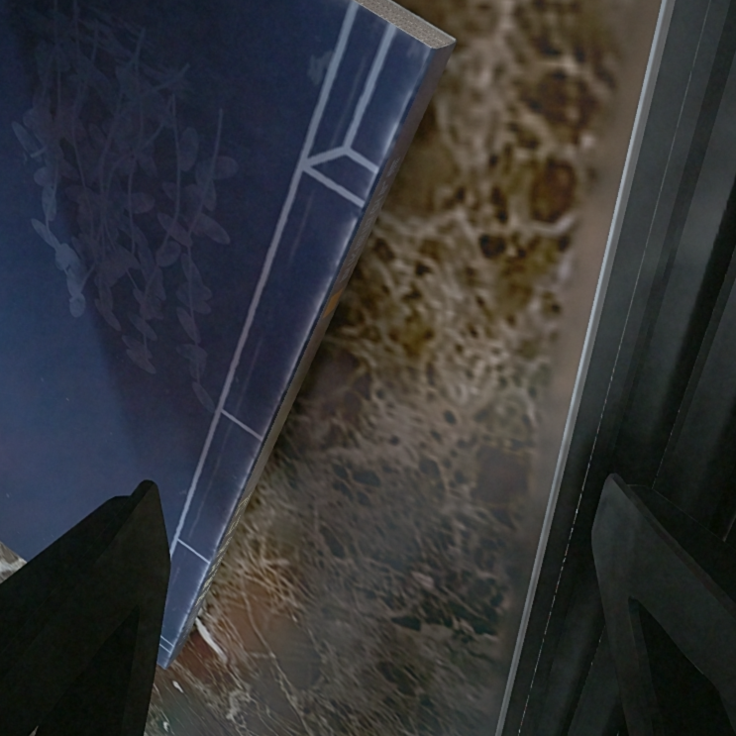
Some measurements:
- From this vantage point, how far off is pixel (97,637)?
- Approx. 7.4 cm
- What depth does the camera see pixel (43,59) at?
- Approx. 9.2 cm
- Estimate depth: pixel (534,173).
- Approx. 7.7 cm
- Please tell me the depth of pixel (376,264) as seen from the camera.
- Approx. 9.4 cm
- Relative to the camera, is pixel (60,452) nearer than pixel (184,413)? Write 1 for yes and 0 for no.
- 0
